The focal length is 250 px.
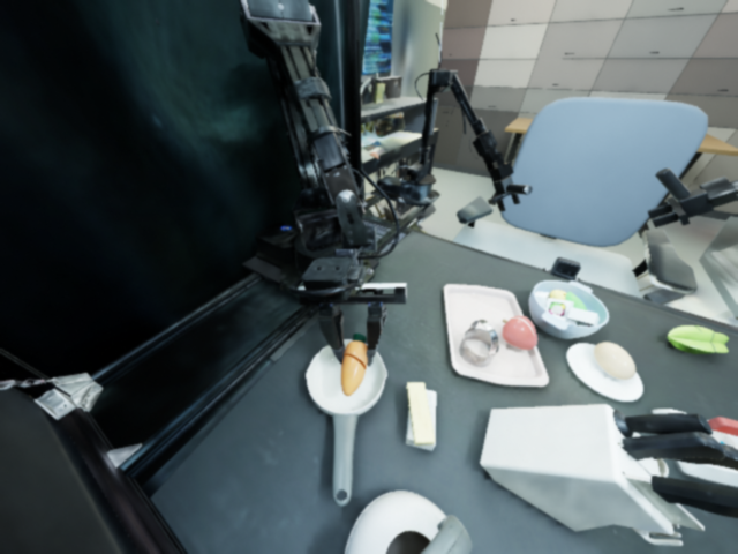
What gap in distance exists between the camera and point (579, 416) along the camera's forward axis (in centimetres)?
25.1

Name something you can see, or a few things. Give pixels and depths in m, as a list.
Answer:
- green toy (694, 344): 0.422 m
- pale blue container (577, 330): 0.421 m
- orange carrot (354, 350): 0.342 m

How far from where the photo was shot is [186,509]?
280 millimetres

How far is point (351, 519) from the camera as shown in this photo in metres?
0.275

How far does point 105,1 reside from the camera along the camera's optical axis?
0.290m

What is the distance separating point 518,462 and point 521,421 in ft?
0.151

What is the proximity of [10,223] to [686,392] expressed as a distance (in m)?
0.926

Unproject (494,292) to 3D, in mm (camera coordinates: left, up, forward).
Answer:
(-272, -34, 539)

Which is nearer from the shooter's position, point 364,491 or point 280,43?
point 364,491

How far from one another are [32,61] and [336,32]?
0.502 meters

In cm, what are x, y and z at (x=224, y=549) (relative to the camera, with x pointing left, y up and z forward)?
(15.0, -28.3, 25.7)

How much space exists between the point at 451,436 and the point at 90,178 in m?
0.572

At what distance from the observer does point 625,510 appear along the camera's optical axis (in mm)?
208

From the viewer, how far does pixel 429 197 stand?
0.888 m

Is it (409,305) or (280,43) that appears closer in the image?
(280,43)

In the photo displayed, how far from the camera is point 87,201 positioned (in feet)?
1.026

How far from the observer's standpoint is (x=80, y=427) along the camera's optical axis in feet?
1.086

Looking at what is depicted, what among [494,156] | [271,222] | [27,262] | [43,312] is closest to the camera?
[27,262]
